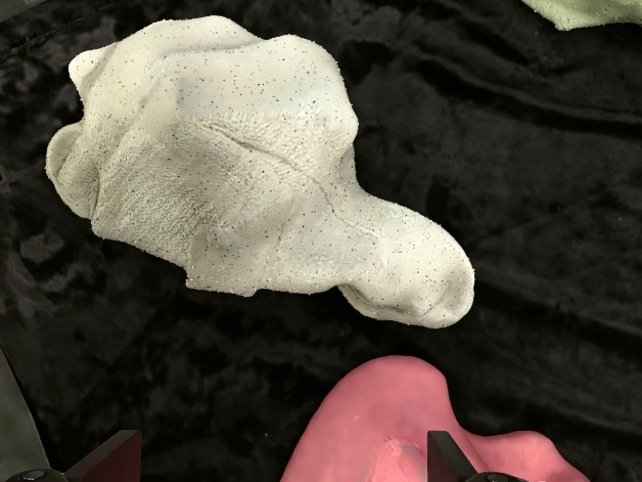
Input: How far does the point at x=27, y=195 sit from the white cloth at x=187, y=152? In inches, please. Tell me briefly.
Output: Close to 5.4 in.
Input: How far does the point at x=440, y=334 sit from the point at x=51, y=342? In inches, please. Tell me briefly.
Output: Close to 9.0 in.
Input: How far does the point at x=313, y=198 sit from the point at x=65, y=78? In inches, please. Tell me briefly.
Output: Close to 6.8 in.
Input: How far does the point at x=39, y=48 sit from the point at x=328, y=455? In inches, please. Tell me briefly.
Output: Close to 11.1 in.
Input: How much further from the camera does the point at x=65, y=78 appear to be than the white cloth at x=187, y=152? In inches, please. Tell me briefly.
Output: Around 2.9 in, I think.
